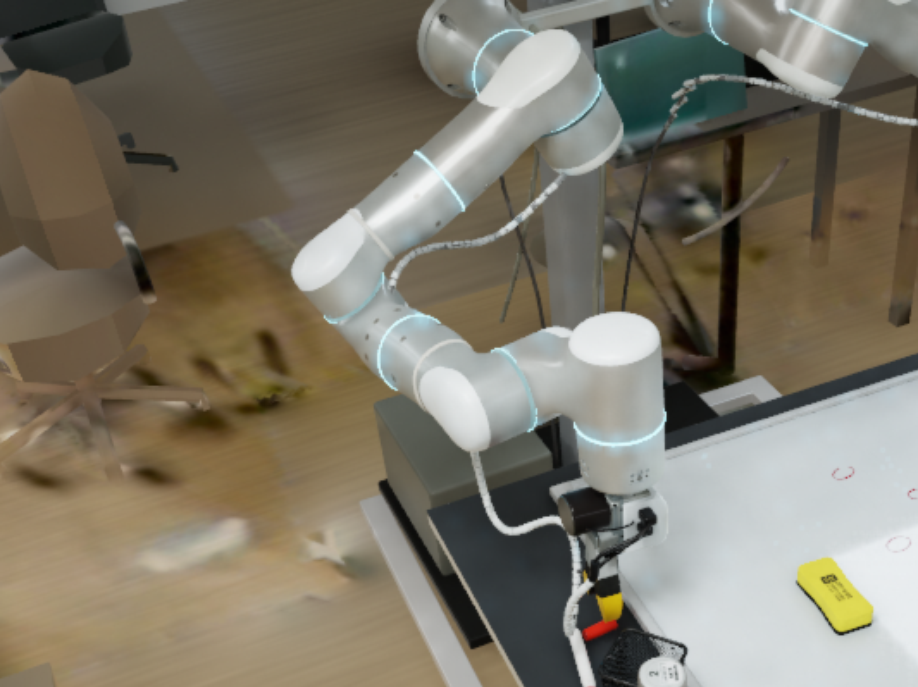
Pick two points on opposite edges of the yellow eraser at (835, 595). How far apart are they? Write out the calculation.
Physical span ≈ 11.1 cm
Endpoints: (809, 563), (861, 628)
Apparent span = √((861 - 809)² + (628 - 563)²) = 83 px
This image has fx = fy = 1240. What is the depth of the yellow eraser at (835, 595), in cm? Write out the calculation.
Distance from the camera = focal length × physical span / apparent span = 1240 × 11.1 / 83 = 165.8 cm
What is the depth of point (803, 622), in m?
1.558
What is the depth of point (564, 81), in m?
1.646
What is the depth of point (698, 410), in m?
3.080
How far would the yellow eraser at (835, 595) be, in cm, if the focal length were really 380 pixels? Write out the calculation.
Distance from the camera = focal length × physical span / apparent span = 380 × 11.1 / 83 = 50.8 cm
